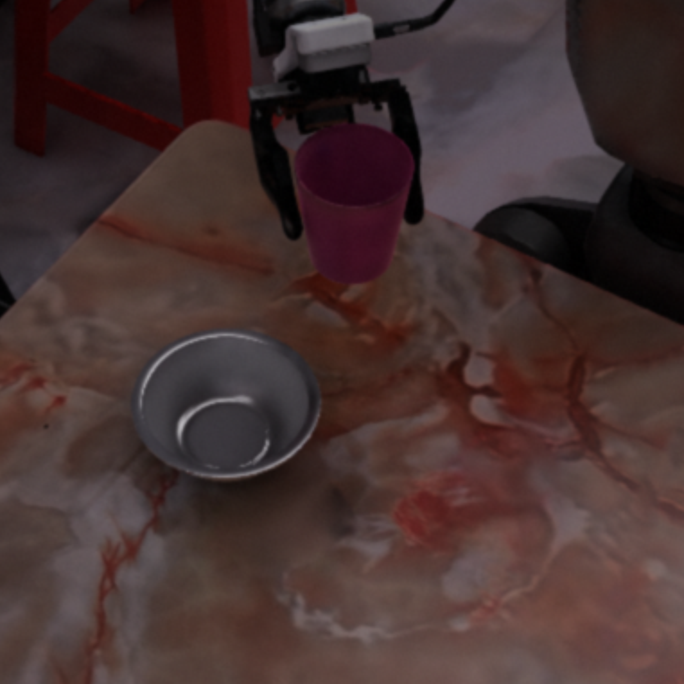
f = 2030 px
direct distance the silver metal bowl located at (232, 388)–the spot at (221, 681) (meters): 0.2
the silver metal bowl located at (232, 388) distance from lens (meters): 1.4
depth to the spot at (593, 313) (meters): 1.5
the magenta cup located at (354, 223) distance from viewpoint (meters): 1.3
